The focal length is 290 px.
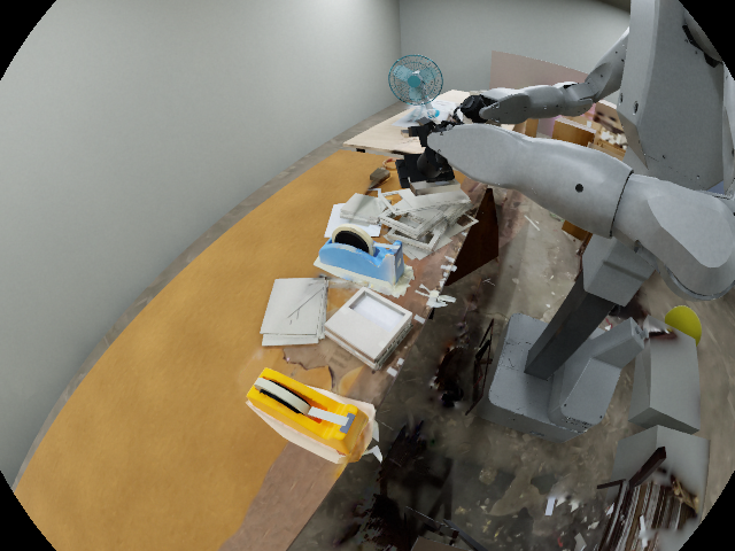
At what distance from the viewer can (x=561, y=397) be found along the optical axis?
84.2 centimetres

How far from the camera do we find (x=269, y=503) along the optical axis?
33.1 centimetres

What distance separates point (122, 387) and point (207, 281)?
1.182 ft

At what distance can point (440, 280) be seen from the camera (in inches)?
24.85

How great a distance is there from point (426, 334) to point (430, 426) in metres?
0.507

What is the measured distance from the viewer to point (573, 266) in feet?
5.800

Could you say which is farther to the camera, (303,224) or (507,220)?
(507,220)

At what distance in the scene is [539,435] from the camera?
97.1 centimetres

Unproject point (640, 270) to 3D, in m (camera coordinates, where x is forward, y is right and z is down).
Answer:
(0.489, 0.686, -0.013)

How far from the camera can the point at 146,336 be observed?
0.559m

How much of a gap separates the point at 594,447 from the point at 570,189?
147.1 cm

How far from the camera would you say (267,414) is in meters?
0.425

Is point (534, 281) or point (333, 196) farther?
point (534, 281)

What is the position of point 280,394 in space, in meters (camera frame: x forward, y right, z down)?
(0.357, -0.119, 0.162)

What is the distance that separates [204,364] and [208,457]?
198 millimetres

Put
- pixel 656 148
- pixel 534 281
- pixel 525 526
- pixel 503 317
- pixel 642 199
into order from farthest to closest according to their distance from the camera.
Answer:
pixel 534 281
pixel 503 317
pixel 525 526
pixel 656 148
pixel 642 199

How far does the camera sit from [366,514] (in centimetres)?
89.9
